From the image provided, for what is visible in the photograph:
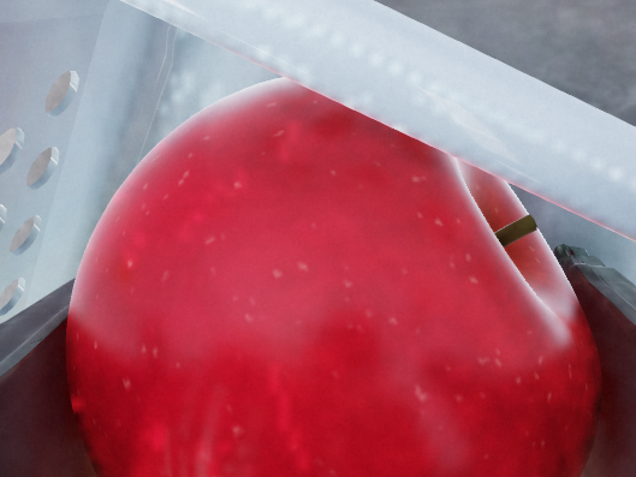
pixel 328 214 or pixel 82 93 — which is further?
pixel 82 93

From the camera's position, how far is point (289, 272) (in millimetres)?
83

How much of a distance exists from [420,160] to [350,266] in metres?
0.017

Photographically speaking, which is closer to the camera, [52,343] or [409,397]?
[409,397]

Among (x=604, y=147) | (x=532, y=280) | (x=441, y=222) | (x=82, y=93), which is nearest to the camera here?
(x=604, y=147)

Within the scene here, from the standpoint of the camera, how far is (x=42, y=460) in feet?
0.340

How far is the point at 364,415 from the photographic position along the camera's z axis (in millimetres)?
81

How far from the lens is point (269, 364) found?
0.082 metres

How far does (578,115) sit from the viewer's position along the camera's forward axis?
0.067 meters

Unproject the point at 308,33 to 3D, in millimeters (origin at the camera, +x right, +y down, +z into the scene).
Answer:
(-1, -17, 65)

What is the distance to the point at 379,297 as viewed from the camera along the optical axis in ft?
0.270

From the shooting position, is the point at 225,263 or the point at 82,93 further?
the point at 82,93

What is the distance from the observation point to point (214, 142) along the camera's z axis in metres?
0.096

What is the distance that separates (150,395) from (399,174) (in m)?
0.037

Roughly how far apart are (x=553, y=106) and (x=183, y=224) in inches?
1.72

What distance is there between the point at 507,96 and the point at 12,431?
0.228ft

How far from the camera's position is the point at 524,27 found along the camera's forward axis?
13.4cm

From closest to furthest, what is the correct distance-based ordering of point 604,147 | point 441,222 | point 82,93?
point 604,147 → point 441,222 → point 82,93

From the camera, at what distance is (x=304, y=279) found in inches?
3.26

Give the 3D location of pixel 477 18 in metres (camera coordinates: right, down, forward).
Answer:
(0.028, -0.038, 0.135)

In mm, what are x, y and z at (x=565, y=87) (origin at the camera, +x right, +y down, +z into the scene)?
(44, -27, 137)

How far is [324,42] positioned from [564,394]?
5.2 cm

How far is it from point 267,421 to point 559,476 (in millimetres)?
38
